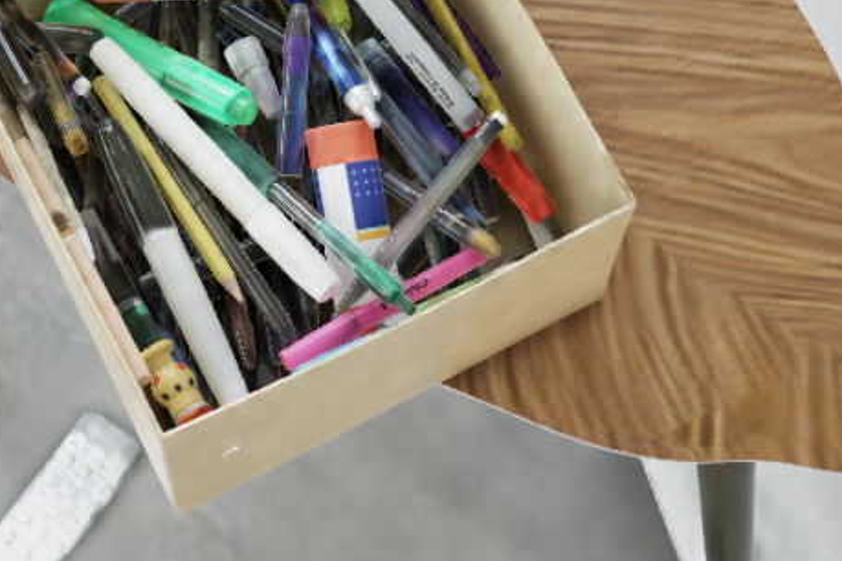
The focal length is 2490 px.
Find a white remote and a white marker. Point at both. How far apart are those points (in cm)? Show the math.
White remote: at (88, 450), depth ~ 148.5 cm
White marker: at (204, 164), depth ~ 99.3 cm
Offset across the image ~ 20.3 cm
Depth offset = 148.5 - 99.3 = 49.2 cm
Distance = sqrt(offset across the image**2 + depth offset**2) = sqrt(20.3**2 + 49.2**2) = 53.2 cm
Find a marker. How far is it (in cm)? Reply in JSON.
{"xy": [199, 334], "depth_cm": 97.2}
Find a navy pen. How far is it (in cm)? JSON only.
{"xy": [422, 118], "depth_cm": 101.3}
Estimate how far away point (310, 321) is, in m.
1.01
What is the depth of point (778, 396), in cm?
101.9
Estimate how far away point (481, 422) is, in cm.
149.4
